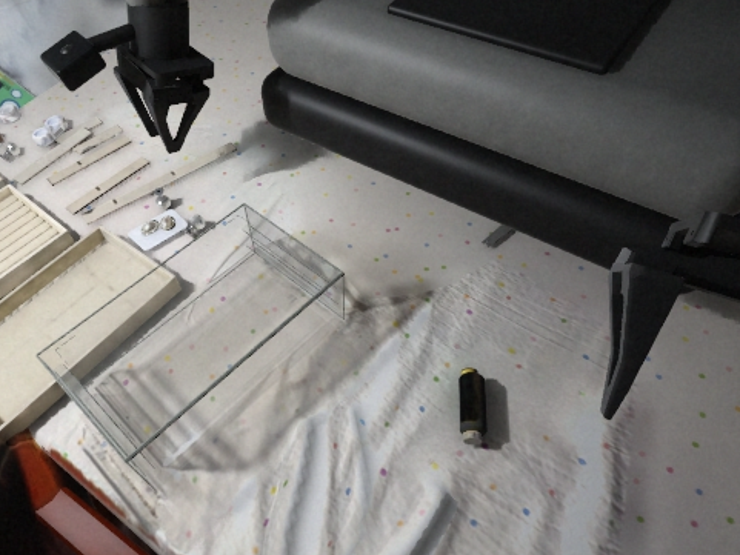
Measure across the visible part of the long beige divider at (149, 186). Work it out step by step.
True span: about 21.1 cm
Opposite edges: (84, 219), (233, 145)
Span in pixels = sqrt((233 - 84)^2 + (219 - 145)^2) = 166 px
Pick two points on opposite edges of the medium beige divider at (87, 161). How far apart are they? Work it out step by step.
True span: about 12.0 cm
Opposite edges: (49, 182), (129, 138)
Span in pixels = sqrt((129 - 49)^2 + (182 - 138)^2) = 91 px
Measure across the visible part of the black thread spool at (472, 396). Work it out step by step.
True span: about 6.9 cm
Opposite edges: (471, 367), (474, 444)
Span in pixels = sqrt((474 - 471)^2 + (444 - 367)^2) = 77 px
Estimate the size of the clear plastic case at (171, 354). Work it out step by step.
True span: about 23.9 cm
Opposite edges: (94, 425), (298, 239)
Span in pixels = sqrt((298 - 94)^2 + (425 - 239)^2) = 276 px
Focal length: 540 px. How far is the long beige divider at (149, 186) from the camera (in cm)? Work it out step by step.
Depth = focal length * true span / span in pixels = 540 * 21.1 / 166 = 68.6 cm
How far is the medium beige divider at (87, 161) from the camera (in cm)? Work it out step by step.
Depth = focal length * true span / span in pixels = 540 * 12.0 / 91 = 71.2 cm
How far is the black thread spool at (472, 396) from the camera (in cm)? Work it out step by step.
Depth = focal length * true span / span in pixels = 540 * 6.9 / 77 = 48.4 cm
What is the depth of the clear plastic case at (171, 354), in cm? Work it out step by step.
Depth = focal length * true span / span in pixels = 540 * 23.9 / 276 = 46.8 cm
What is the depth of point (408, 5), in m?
0.483
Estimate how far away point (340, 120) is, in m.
0.566
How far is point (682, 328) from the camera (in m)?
0.510
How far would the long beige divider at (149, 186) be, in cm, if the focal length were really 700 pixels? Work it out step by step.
Depth = focal length * true span / span in pixels = 700 * 21.1 / 166 = 89.0 cm
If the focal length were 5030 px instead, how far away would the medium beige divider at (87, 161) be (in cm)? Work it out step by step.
Depth = focal length * true span / span in pixels = 5030 * 12.0 / 91 = 663.3 cm
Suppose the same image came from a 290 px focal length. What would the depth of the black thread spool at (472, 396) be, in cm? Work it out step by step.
Depth = focal length * true span / span in pixels = 290 * 6.9 / 77 = 26.0 cm
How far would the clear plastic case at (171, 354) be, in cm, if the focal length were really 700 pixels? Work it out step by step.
Depth = focal length * true span / span in pixels = 700 * 23.9 / 276 = 60.6 cm
